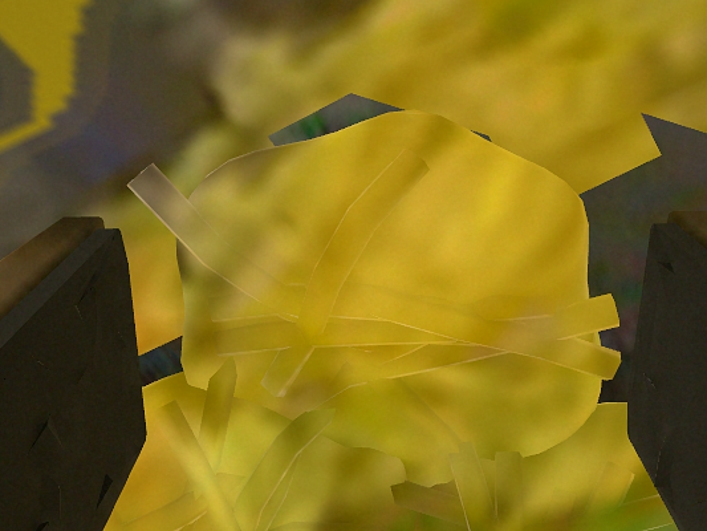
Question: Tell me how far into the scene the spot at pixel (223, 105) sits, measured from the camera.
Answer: About 9.2 cm.

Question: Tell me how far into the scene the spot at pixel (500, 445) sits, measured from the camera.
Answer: About 9.7 cm.

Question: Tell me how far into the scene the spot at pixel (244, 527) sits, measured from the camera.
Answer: About 9.8 cm.

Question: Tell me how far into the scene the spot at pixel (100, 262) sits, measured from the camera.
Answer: About 7.2 cm.

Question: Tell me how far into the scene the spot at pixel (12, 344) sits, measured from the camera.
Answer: About 5.4 cm.

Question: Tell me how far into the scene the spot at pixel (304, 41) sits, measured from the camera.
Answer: About 8.9 cm.

